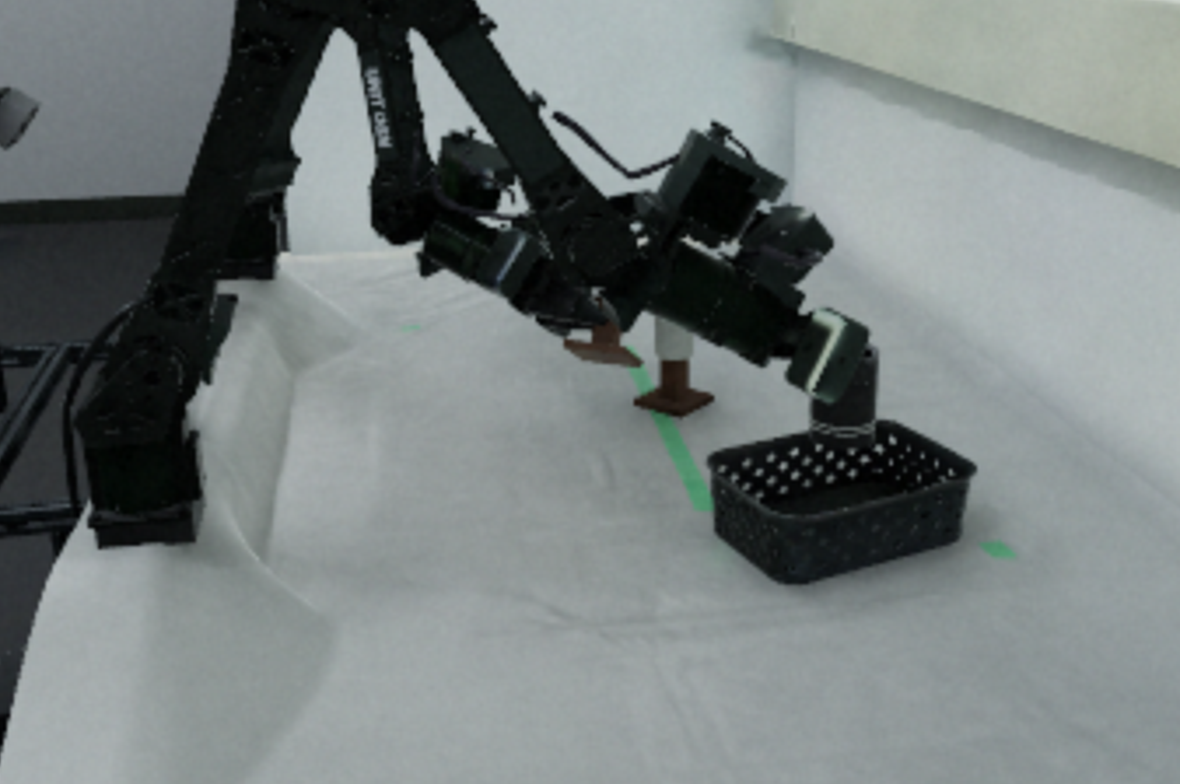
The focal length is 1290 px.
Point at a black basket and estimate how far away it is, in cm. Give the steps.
Pixel: (789, 530)
Opposite edges: (714, 526), (976, 473)
Size in pixels = sqrt((976 - 714)^2 + (526 - 473)^2) = 267 px
True size: about 21.4 cm
Depth = focal length * true size / size in pixels = 1290 * 21.4 / 267 = 103.4 cm
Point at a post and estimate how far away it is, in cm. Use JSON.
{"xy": [604, 348], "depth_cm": 116.9}
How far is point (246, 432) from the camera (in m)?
1.121
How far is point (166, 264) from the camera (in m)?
0.804
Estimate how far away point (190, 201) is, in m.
0.798
